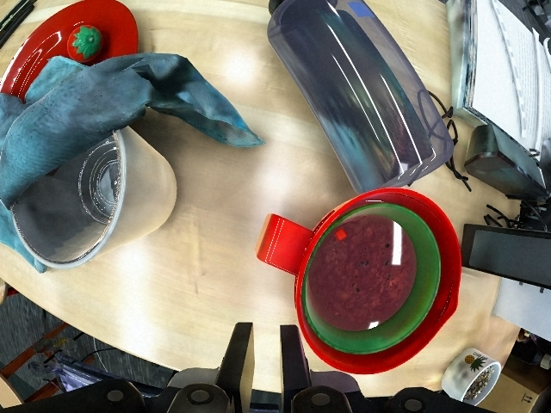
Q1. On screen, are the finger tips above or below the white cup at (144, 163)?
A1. The finger tips appear below the white cup at (144, 163) in the frame.

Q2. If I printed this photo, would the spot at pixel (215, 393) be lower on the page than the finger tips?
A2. Yes.

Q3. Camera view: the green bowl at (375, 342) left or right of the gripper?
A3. Should be right.

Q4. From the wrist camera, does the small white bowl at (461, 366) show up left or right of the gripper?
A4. From what I can see, right.

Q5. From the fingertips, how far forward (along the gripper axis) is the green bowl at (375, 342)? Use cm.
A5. Approximately 9.0 centimeters.

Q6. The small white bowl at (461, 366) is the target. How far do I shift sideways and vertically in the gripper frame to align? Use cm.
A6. It's 25.2 centimeters to the right and 16.5 centimeters down in the gripper's frame.

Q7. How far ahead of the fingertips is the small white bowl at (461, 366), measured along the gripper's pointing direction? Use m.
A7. 0.139 meters or so.

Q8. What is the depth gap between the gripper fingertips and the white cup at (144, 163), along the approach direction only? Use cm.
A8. Still 4.9 centimeters.

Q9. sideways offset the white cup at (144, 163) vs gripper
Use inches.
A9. Just about 2.9 inches to the left.

